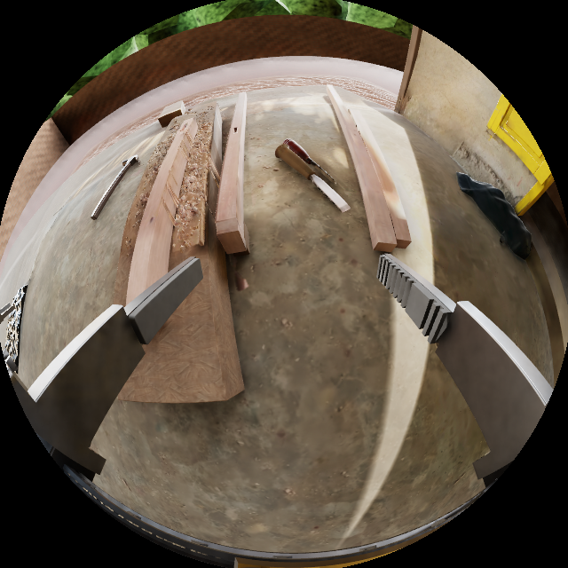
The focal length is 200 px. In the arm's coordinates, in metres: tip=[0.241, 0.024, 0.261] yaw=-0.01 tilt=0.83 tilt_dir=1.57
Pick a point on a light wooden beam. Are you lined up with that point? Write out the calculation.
Light wooden beam: pixel (152, 256)
Going straight down, the gripper lands at: (292, 328)
Gap right in the picture ≈ -0.158 m
Gap up in the picture ≈ 0.054 m
Picture right, in the arm's axes = (cos(yaw), sin(yaw)) = (cos(-0.01), sin(-0.01)) = (1.000, -0.010)
Picture up, in the arm's axes = (-sin(yaw), cos(yaw)) = (0.010, 1.000)
Move = gap right × picture right + gap up × picture up = -0.158 × (1.000, -0.010) + 0.054 × (0.010, 1.000) = (-0.157, 0.056) m
Goal = tip + move = (0.241, 0.024) + (-0.157, 0.056) = (0.084, 0.080) m
Length of the move = √((-0.157)² + 0.056²) = 0.167 m
Lined up (within 0.02 m)? 0.167 ≥ 0.02, so no
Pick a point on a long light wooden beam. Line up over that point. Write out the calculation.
Long light wooden beam: pixel (230, 240)
Going straight down, the gripper lands at: (292, 328)
Gap right in the picture ≈ -0.084 m
Gap up in the picture ≈ 0.108 m
Picture right, in the arm's axes = (cos(yaw), sin(yaw)) = (cos(-0.01), sin(-0.01)) = (1.000, -0.010)
Picture up, in the arm's axes = (-sin(yaw), cos(yaw)) = (0.010, 1.000)
Move = gap right × picture right + gap up × picture up = -0.084 × (1.000, -0.010) + 0.108 × (0.010, 1.000) = (-0.083, 0.109) m
Goal = tip + move = (0.241, 0.024) + (-0.083, 0.109) = (0.158, 0.133) m
Length of the move = √((-0.083)² + 0.109²) = 0.137 m
Lined up before moving (within 0.02 m)? 0.137 ≥ 0.02, so no
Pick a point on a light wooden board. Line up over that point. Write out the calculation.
Light wooden board: pixel (374, 191)
Going straight down, the gripper lands at: (292, 328)
Gap right in the picture ≈ 0.165 m
Gap up in the picture ≈ 0.250 m
Picture right, in the arm's axes = (cos(yaw), sin(yaw)) = (cos(-0.01), sin(-0.01)) = (1.000, -0.010)
Picture up, in the arm's axes = (-sin(yaw), cos(yaw)) = (0.010, 1.000)
Move = gap right × picture right + gap up × picture up = 0.165 × (1.000, -0.010) + 0.250 × (0.010, 1.000) = (0.168, 0.248) m
Goal = tip + move = (0.241, 0.024) + (0.168, 0.248) = (0.409, 0.272) m
Length of the move = √(0.168² + 0.248²) = 0.300 m
Lined up before moving (within 0.02 m)? 0.300 ≥ 0.02, so no
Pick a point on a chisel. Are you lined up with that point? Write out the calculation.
Chisel: pixel (305, 158)
Going straight down, the gripper lands at: (292, 328)
Gap right in the picture ≈ 0.036 m
Gap up in the picture ≈ 0.374 m
Picture right, in the arm's axes = (cos(yaw), sin(yaw)) = (cos(-0.01), sin(-0.01)) = (1.000, -0.010)
Picture up, in the arm's axes = (-sin(yaw), cos(yaw)) = (0.010, 1.000)
Move = gap right × picture right + gap up × picture up = 0.036 × (1.000, -0.010) + 0.374 × (0.010, 1.000) = (0.040, 0.374) m
Goal = tip + move = (0.241, 0.024) + (0.040, 0.374) = (0.281, 0.398) m
Length of the move = √(0.040² + 0.374²) = 0.376 m
Lined up (within 0.02 m)? 0.376 ≥ 0.02, so no
